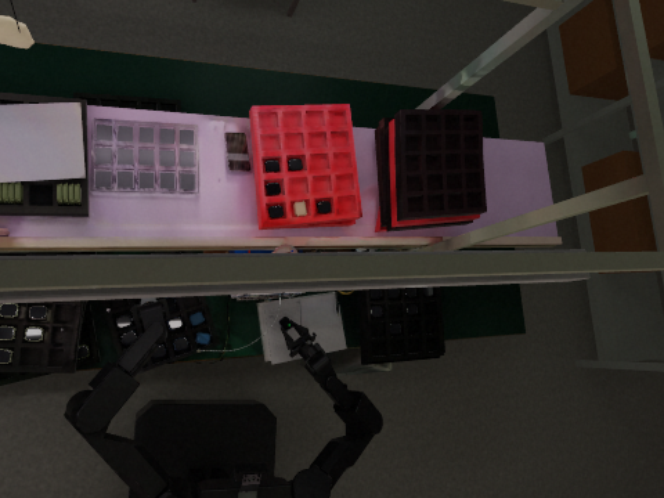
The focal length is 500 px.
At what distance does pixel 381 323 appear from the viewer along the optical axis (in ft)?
5.880

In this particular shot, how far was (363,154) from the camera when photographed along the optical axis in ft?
5.763

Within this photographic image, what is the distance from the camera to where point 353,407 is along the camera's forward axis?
1.696 meters

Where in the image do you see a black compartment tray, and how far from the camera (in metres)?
(433, 183), 1.585 metres

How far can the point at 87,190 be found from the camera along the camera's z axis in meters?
1.374

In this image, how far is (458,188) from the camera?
1.591 metres

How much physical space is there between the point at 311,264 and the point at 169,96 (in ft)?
4.583

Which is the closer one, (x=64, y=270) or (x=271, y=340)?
(x=64, y=270)

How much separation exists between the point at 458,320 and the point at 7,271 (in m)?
1.800

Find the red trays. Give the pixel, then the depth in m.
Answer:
(317, 125), 1.641 m

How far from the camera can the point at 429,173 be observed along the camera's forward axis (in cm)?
156.0

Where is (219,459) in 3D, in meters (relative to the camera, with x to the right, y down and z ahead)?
(-0.487, 0.910, 2.131)

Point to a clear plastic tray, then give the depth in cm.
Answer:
(165,165), 148.8 cm

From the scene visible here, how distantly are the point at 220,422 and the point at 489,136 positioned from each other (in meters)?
1.756

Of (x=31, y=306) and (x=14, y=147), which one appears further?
(x=31, y=306)

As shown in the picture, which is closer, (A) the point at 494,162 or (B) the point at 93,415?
(B) the point at 93,415

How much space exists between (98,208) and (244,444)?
128.3cm

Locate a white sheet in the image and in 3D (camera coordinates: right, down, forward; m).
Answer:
(28, 157), at (-0.812, -0.246, 1.300)

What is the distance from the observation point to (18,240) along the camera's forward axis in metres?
1.298

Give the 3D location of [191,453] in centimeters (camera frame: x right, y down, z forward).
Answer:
(-59.7, 86.7, 209.5)

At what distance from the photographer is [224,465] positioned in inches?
84.08
